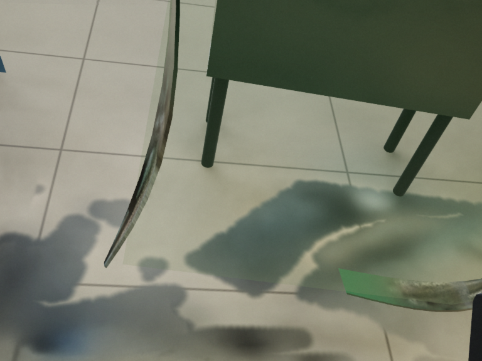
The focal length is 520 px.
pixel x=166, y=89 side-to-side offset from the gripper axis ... left 55 mm
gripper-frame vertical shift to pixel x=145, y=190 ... down 55 mm
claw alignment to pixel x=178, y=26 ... left 38 mm, then up 87 mm
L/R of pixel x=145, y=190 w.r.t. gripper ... left
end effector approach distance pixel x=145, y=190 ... 424 mm
